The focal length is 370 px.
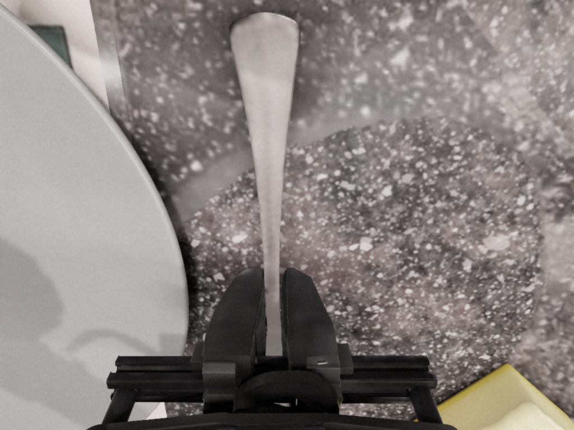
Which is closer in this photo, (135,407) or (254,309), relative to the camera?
(254,309)

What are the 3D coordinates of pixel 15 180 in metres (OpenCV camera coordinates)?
(-0.107, -0.014, 0.147)

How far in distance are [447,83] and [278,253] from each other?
0.285 ft

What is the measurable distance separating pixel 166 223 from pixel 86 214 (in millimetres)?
37

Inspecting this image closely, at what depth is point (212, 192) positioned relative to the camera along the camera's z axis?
0.155m

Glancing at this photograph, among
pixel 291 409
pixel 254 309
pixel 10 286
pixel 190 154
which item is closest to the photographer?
pixel 291 409

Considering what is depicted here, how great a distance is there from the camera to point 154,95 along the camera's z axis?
0.139 metres

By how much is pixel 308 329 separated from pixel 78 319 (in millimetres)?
120

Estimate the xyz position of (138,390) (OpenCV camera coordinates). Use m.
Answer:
(-0.047, 0.055, 0.117)

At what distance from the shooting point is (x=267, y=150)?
12.4 cm

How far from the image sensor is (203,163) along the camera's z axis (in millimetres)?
150

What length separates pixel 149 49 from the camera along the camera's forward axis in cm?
13.3

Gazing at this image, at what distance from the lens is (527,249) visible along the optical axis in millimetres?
161

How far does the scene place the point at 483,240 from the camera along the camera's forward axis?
6.31 inches

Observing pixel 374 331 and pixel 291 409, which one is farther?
pixel 374 331

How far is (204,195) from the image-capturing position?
0.156 meters

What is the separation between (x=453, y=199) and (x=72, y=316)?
179 millimetres
